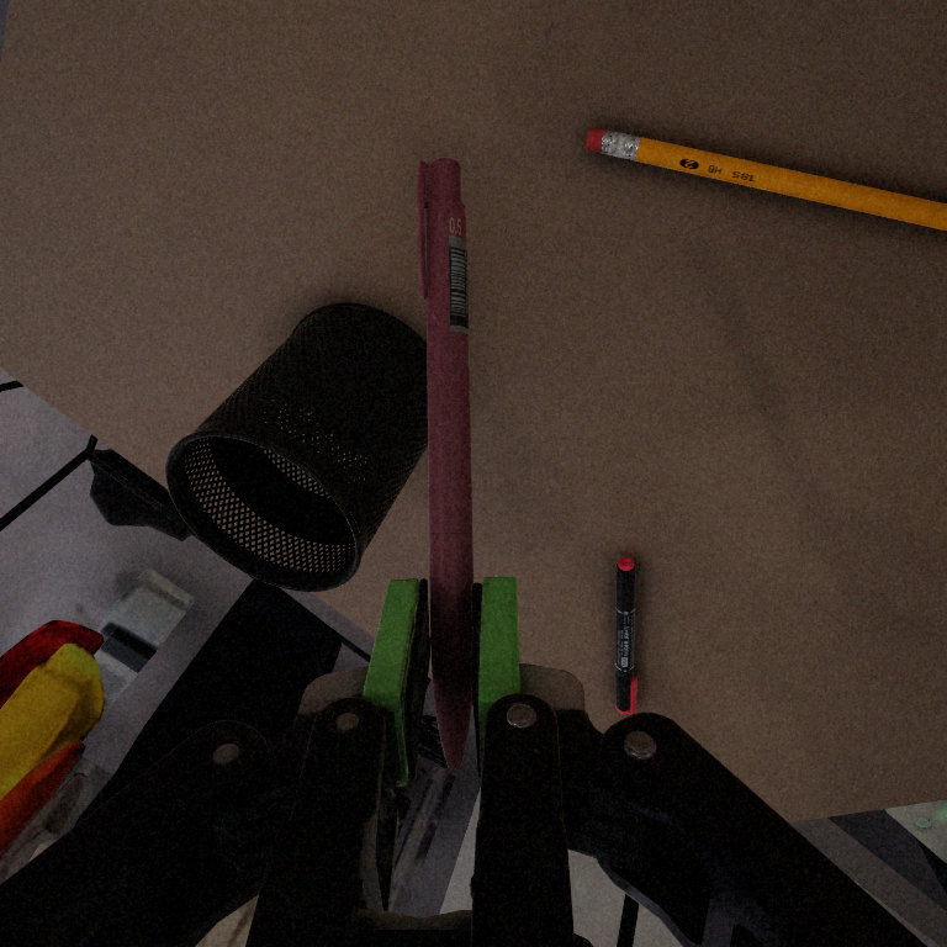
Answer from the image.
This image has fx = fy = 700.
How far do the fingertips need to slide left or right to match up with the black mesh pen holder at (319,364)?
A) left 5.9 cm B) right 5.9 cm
A) left 5.9 cm
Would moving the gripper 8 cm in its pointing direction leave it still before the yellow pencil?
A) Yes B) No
A) Yes
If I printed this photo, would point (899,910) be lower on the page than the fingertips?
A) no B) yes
B) yes
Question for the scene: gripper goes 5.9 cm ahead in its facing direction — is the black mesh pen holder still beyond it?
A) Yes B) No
A) Yes
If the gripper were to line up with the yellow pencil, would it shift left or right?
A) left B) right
B) right
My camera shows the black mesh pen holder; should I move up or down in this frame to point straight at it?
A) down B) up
B) up
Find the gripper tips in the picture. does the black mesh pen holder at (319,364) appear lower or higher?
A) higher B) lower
A) higher
